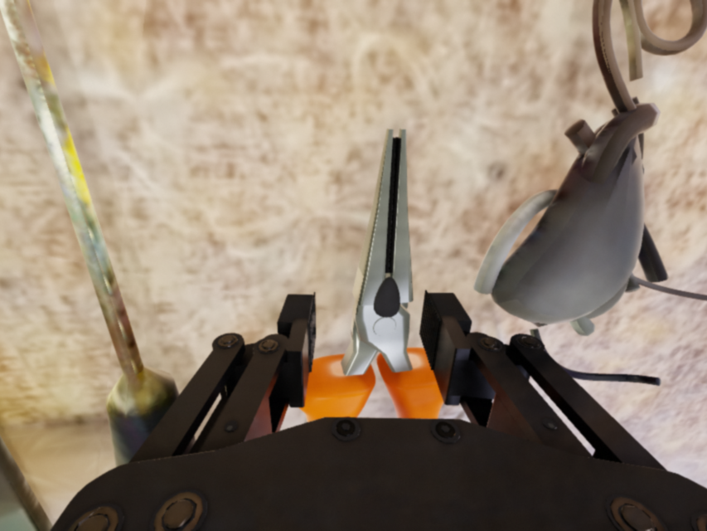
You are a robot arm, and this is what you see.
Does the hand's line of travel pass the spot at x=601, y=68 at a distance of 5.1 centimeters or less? No
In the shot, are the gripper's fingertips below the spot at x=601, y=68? Yes.
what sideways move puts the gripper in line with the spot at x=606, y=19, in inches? Estimate: 2.3 inches to the right.
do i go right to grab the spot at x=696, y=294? Yes
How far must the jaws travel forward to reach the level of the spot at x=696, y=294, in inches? Around 0.2 inches forward.
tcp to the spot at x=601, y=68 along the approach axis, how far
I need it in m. 0.007 meters ahead.
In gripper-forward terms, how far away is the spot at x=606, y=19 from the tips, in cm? That'd be 0.8 centimeters.
